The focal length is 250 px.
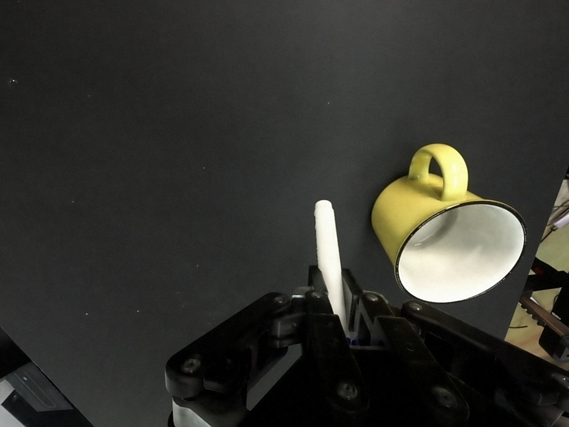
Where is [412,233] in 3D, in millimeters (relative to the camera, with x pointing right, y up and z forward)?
(92, -14, 183)

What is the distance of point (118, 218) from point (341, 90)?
0.850 ft

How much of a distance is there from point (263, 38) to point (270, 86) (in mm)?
34

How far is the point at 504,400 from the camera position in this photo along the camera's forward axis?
8.2 cm

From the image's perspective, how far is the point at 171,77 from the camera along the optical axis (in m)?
0.213

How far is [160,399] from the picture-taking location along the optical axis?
1.402 feet

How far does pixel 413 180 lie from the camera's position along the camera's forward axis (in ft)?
0.758

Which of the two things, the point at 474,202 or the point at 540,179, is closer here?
the point at 474,202

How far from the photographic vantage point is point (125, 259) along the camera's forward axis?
297 mm

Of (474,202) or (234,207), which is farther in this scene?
(234,207)

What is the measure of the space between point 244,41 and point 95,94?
137 millimetres

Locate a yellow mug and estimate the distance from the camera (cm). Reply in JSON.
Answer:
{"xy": [426, 251], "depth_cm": 26.5}

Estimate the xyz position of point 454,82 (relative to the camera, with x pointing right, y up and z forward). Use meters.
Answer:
(0.145, 0.111, 0.216)

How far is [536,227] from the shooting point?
0.281m

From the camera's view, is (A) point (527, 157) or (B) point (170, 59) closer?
(B) point (170, 59)

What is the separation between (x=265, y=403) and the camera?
0.069m

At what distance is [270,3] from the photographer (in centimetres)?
19.1

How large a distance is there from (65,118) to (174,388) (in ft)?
0.864
